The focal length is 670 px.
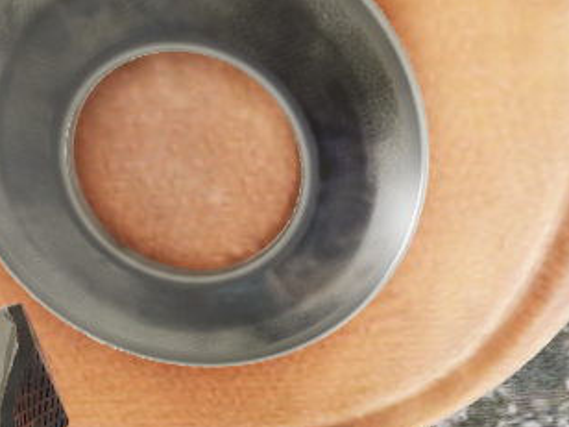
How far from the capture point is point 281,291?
20.3 cm

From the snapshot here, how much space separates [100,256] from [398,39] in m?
0.106

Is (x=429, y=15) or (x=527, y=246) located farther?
(x=527, y=246)

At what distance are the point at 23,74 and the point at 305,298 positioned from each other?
0.330ft

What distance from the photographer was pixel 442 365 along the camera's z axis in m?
0.215

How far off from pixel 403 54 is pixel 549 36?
3.7 cm

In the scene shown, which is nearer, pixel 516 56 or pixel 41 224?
pixel 516 56

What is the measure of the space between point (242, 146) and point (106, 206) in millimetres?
46

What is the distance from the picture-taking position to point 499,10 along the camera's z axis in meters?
0.172

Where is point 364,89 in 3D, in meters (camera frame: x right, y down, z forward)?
(0.021, -0.032, 0.178)

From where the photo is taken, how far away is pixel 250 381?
0.733 ft

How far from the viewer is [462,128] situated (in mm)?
184

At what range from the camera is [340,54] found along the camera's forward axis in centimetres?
17.5

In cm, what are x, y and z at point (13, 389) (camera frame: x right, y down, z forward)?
(-4.2, 2.7, 10.5)

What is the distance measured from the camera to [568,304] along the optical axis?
20.2 cm

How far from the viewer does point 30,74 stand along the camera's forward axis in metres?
0.184

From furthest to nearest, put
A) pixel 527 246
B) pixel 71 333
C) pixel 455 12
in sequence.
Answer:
pixel 71 333 > pixel 527 246 > pixel 455 12
